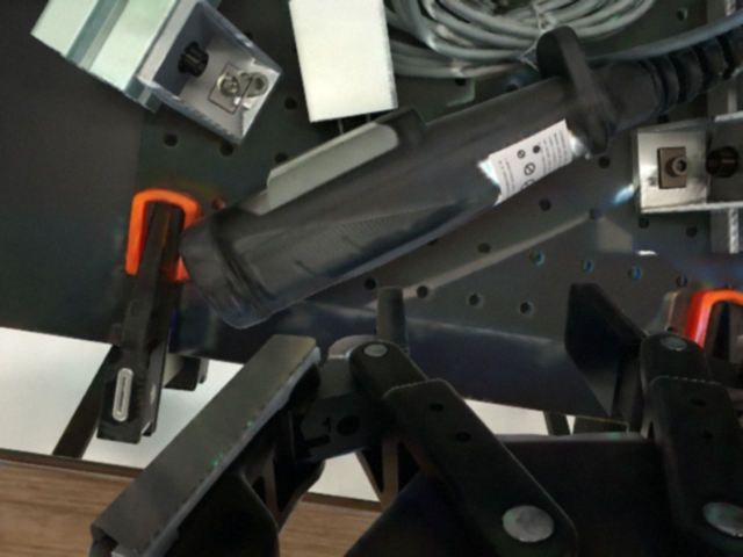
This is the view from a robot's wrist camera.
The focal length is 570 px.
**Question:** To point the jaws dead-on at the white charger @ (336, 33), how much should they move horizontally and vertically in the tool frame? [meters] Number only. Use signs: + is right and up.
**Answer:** (-0.048, +0.082)

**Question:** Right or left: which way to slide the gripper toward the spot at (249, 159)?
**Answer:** left

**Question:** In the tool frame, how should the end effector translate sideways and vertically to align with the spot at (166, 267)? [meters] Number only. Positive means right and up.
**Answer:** (-0.123, -0.013)

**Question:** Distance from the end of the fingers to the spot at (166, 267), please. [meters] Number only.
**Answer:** 0.145

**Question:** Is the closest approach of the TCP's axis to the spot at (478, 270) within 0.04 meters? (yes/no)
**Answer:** Yes.

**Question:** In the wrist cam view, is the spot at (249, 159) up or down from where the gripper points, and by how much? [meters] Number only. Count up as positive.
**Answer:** +0.029

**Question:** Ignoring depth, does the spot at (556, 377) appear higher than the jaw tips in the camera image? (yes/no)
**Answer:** No.

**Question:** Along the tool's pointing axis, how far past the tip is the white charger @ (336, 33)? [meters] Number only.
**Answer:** 0.091

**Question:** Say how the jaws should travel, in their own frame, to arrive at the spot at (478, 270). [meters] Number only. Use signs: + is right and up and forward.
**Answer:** (+0.018, -0.022, +0.096)

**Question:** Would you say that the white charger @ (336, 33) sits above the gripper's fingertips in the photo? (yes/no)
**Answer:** Yes.

